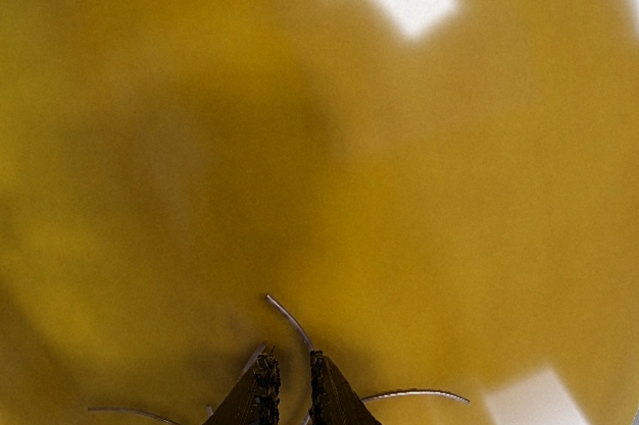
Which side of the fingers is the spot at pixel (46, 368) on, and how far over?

87 mm to the left to line up with the spot at pixel (46, 368).

